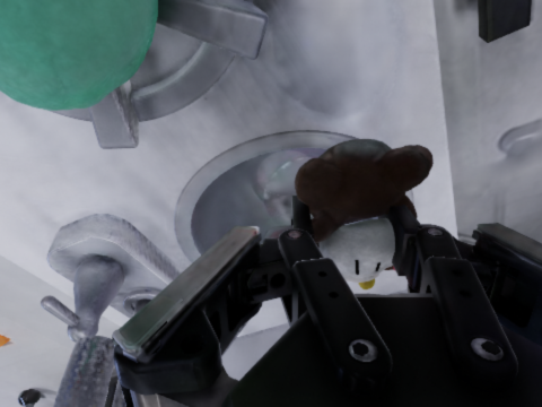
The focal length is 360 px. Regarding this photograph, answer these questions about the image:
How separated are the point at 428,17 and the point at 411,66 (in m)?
0.022

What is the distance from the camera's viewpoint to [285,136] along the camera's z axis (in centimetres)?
19.8

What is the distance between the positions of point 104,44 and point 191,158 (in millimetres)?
108

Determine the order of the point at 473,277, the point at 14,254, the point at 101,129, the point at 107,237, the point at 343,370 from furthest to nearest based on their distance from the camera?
1. the point at 14,254
2. the point at 107,237
3. the point at 101,129
4. the point at 473,277
5. the point at 343,370

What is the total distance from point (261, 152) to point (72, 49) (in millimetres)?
120

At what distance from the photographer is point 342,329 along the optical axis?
80 millimetres

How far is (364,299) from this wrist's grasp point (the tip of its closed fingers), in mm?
78

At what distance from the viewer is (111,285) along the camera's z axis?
22.5 cm

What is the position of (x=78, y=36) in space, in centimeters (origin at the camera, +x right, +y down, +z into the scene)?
(-5.0, -4.3, 9.5)

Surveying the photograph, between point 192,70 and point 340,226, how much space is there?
94 mm

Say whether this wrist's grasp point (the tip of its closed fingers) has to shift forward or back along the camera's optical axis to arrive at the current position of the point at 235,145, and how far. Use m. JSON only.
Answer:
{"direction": "forward", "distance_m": 0.029}

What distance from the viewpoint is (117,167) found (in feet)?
0.682

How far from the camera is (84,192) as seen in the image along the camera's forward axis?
219mm

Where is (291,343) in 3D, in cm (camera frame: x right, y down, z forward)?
(0.5, 3.3, 8.5)

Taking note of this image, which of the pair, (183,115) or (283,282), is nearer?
(283,282)

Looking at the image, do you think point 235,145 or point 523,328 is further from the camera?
point 235,145

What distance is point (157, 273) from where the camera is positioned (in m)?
0.251

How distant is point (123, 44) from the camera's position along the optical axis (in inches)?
4.09

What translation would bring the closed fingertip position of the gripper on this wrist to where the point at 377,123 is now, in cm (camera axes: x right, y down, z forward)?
(2.5, -4.8, 2.5)

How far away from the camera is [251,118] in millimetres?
191

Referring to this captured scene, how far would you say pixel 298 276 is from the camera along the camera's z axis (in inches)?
3.98

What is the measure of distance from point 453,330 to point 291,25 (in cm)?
13.7

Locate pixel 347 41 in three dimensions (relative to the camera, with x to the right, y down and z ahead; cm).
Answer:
(3.5, -7.5, 16.6)

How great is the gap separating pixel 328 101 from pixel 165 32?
0.275ft

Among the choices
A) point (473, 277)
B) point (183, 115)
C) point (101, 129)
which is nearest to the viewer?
point (473, 277)

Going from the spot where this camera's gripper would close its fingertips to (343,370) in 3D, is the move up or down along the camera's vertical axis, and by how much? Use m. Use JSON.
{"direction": "down", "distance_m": 0.029}

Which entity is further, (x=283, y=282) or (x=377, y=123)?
(x=377, y=123)
